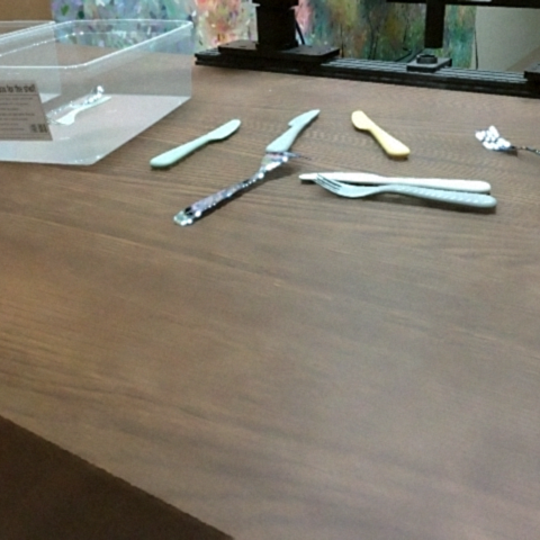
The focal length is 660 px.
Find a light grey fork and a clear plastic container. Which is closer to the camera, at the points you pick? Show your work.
Light grey fork: at (415, 194), depth ≈ 55.7 cm
Clear plastic container: at (131, 66), depth ≈ 70.9 cm
Comparison: 55.7 < 70.9
Closer: light grey fork
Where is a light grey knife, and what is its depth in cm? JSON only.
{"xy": [282, 140], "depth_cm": 70.1}
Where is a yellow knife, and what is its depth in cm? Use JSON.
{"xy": [395, 150], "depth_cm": 66.3}
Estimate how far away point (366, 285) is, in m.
0.44
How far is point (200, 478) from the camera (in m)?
0.29
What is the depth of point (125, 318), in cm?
41.1
